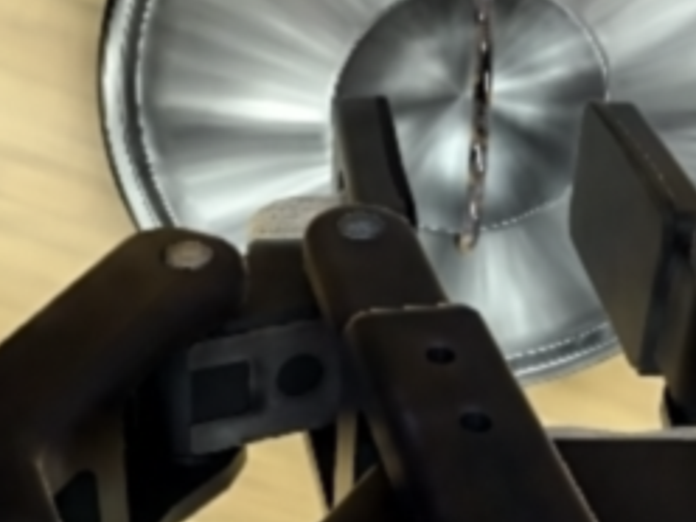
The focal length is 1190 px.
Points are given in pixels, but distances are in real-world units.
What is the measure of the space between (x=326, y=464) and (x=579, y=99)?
93mm

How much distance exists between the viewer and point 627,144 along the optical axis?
0.503 ft

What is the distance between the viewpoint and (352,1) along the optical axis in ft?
0.605

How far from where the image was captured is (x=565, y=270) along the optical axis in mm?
215

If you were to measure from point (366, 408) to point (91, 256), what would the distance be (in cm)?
12.6

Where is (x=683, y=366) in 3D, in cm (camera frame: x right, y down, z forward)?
(3.7, 1.2, 13.7)

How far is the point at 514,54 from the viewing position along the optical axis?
19.5cm

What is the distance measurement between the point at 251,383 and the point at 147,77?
8.6 cm

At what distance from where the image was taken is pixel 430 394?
0.309 feet

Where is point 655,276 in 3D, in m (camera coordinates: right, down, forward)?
(0.035, 0.002, 0.141)

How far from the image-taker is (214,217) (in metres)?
0.207

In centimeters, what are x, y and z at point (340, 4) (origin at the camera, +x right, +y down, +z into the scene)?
(-0.1, -4.0, 18.5)

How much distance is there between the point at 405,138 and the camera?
0.201m

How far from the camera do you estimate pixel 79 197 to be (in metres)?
0.209

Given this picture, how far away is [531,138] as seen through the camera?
0.202 m

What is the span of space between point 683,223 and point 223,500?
13.7 centimetres
